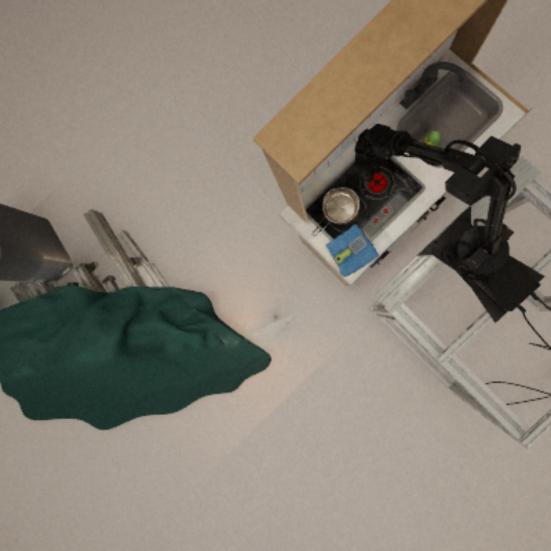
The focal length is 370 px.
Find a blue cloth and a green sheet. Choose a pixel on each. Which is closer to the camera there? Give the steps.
Blue cloth: at (338, 243), depth: about 98.8 cm
Green sheet: at (51, 347), depth: about 153.6 cm
Comparison: 98.8 < 153.6
Answer: blue cloth
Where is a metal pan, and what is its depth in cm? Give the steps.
Position in the image: (345, 210)
Edges: (322, 208), (359, 208)
Size in the image = 359 - 322 = 37 px
Physical size: about 9.9 cm
Distance = focal length * physical size / size in the image = 370 * 9.9 / 37 = 99.0 cm
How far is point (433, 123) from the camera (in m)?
1.05
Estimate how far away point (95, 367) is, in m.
1.49
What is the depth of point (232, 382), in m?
1.49
